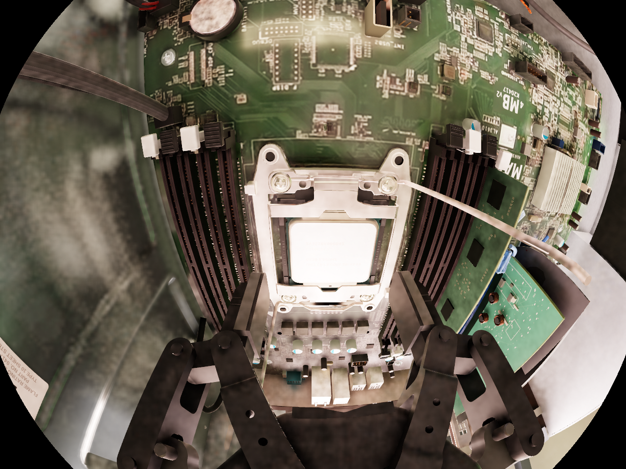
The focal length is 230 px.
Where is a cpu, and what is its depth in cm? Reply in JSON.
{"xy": [348, 242], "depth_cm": 10.9}
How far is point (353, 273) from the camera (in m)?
0.119
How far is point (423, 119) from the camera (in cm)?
8.5
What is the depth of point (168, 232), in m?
0.114
